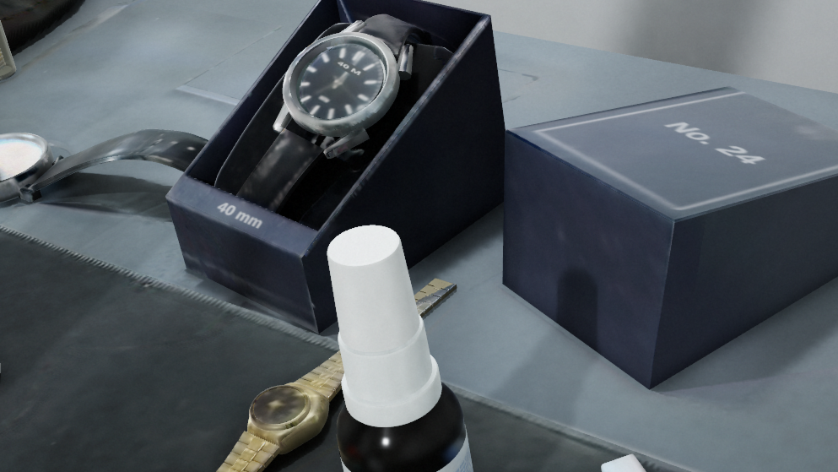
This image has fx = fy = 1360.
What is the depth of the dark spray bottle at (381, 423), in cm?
35.3
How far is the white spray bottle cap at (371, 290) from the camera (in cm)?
33.5
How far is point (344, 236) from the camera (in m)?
0.333
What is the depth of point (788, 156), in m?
0.467
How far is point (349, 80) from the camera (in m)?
0.491
